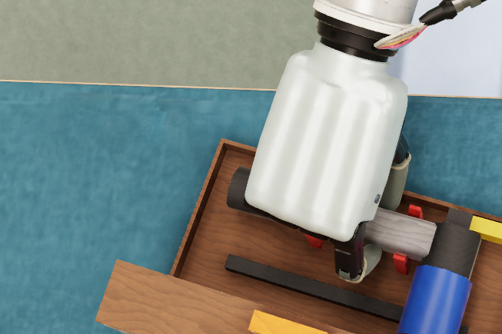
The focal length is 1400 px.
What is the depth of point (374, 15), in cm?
82.6
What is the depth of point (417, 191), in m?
0.97
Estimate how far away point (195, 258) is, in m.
0.97
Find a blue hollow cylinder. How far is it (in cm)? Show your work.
Position in the image: (446, 289)
Edge pixels: (406, 299), (462, 316)
Size in the image = sqrt((462 - 406)^2 + (316 - 299)^2) = 59 px
True size ≈ 3.8 cm
Distance from the camera = focal length * true size / size in the image = 1400 * 3.8 / 59 = 90.2 cm
